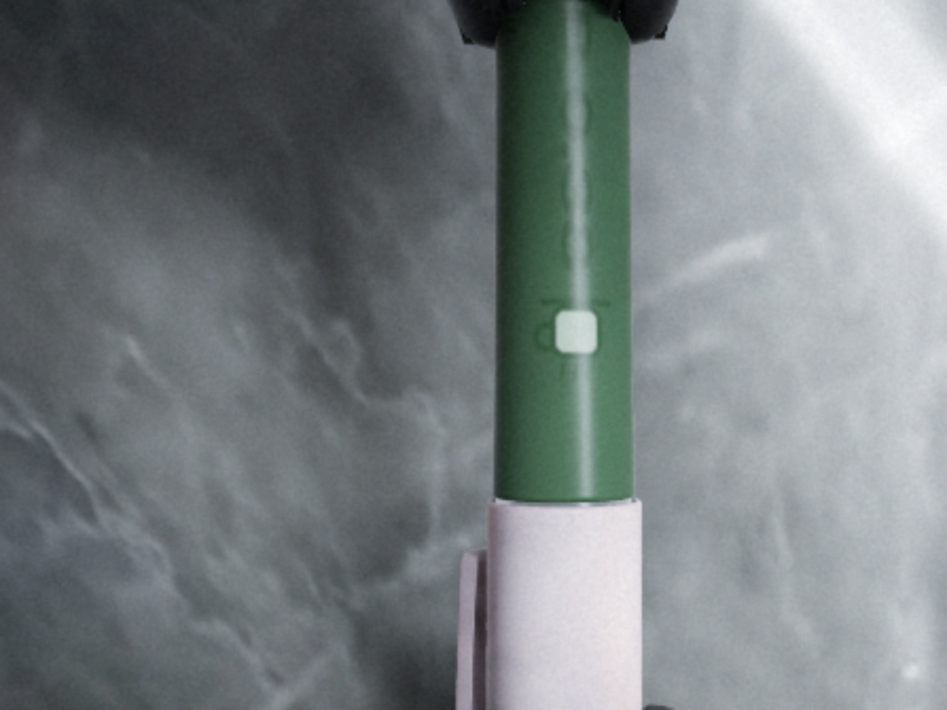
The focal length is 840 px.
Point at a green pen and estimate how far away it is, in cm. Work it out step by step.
Pixel: (573, 463)
Edge pixels: (496, 239), (631, 239)
Span in the image = 631 - 496 = 135 px
Actual span ≈ 1.1 cm
Distance from the camera = focal length * actual span / span in the image = 840 * 1.1 / 135 = 6.8 cm
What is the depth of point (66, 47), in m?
0.115
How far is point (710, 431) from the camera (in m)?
0.122
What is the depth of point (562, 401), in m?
0.065
